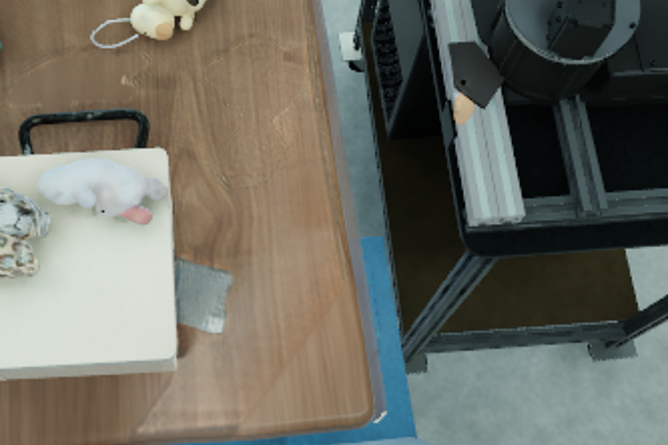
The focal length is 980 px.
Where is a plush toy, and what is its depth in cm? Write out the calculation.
Location: (113, 181)
Opposite edges: (96, 212), (110, 160)
Apparent span = √((110 - 96)² + (212 - 160)²) = 54 px
True span ≈ 3.6 cm
Depth = focal length × true span / apparent span = 980 × 3.6 / 54 = 65.3 cm
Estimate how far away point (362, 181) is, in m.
1.480
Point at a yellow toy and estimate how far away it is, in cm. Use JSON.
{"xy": [147, 23], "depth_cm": 80.9}
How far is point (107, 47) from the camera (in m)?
0.821
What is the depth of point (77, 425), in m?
0.713
